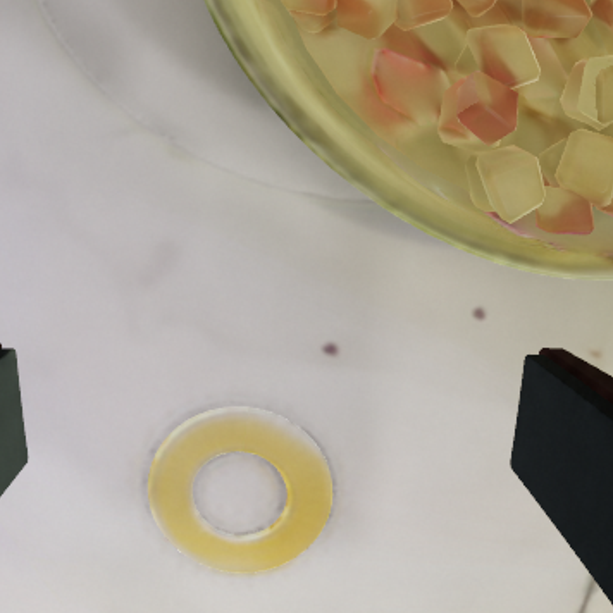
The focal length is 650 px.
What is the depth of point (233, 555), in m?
0.248
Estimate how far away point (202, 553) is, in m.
0.248
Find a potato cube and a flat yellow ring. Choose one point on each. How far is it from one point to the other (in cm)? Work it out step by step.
Potato cube: at (600, 95), depth ≈ 15.9 cm
Flat yellow ring: at (167, 472), depth ≈ 23.8 cm
Gap across the image ≈ 17.7 cm
Depth gap = 23.8 − 15.9 = 7.9 cm
Straight-line distance = √(gap across the image² + depth gap²) = √(17.7² + 7.9²) = 19.4 cm
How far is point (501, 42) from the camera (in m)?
0.159
